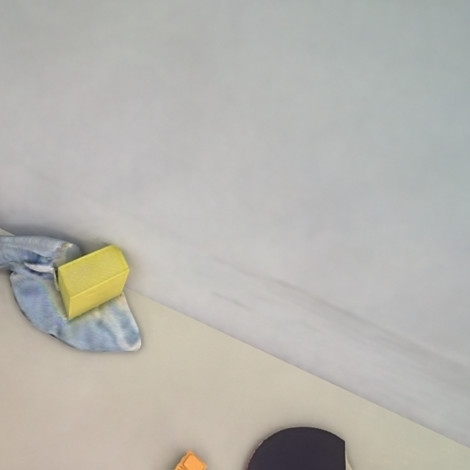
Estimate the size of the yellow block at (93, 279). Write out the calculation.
Real span ≈ 11.7 cm
Opposite edges: (61, 294), (127, 264)
Span in pixels = √((127 − 61)² + (294 − 264)²) = 72 px
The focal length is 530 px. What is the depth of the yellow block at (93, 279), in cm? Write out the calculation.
Distance from the camera = focal length × real span ÷ span in pixels = 530 × 11.7 ÷ 72 = 86.1 cm
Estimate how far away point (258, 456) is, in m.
0.782
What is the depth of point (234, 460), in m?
0.786
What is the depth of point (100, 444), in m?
0.758
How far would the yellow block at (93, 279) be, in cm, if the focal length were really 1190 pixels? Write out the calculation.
Distance from the camera = focal length × real span ÷ span in pixels = 1190 × 11.7 ÷ 72 = 193.4 cm
